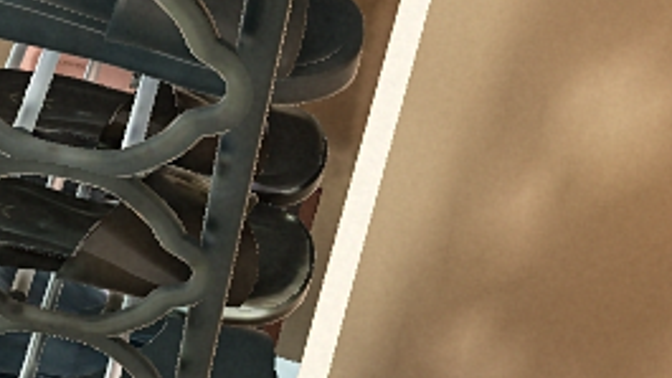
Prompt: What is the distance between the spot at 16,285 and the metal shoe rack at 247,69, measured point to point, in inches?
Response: 10.1

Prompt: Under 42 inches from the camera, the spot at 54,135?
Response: Yes.

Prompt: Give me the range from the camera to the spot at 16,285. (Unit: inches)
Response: 28.7

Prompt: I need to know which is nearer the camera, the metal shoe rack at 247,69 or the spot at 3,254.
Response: metal shoe rack at 247,69

